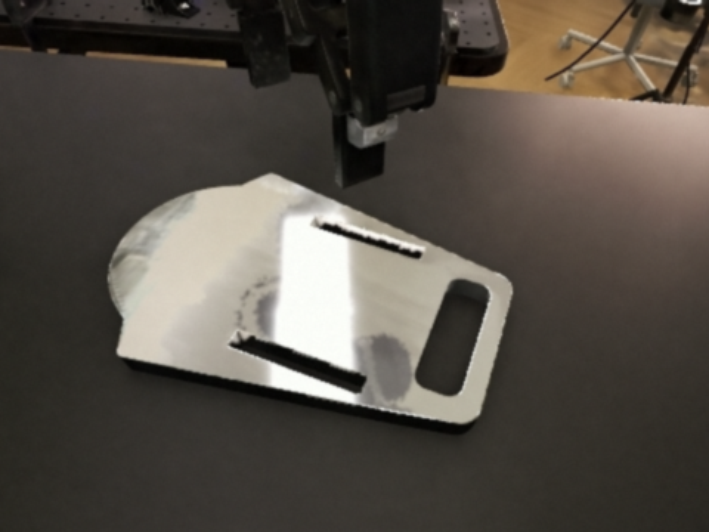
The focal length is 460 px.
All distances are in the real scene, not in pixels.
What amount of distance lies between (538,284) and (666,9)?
0.417 meters

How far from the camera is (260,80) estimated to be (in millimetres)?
251

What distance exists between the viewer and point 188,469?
0.272 meters

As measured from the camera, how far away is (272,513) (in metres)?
0.256

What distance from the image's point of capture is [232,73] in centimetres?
53.5

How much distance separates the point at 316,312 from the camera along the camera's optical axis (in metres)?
0.312

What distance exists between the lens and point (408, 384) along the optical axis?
0.278m

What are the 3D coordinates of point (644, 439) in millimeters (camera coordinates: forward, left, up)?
(272, -180, -108)

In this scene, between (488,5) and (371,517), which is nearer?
(371,517)

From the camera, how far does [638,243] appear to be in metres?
0.371

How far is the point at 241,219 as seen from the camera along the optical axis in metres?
0.366

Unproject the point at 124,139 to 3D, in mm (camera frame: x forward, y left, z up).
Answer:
(460, 215, 119)

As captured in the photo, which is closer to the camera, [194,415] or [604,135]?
[194,415]

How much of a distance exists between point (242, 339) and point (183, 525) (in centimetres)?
10.8

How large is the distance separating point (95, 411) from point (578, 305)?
331mm

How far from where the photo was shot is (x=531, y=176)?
42.4 cm

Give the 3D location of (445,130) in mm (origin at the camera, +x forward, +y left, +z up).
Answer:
(468, -94, 139)

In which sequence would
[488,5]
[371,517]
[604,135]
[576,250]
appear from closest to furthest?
[371,517] → [576,250] → [604,135] → [488,5]

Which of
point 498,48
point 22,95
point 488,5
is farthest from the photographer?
point 488,5

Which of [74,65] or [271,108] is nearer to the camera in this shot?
[271,108]

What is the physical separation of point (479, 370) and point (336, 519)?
0.117 m

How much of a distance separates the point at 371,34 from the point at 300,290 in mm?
213

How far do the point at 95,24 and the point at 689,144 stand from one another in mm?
695
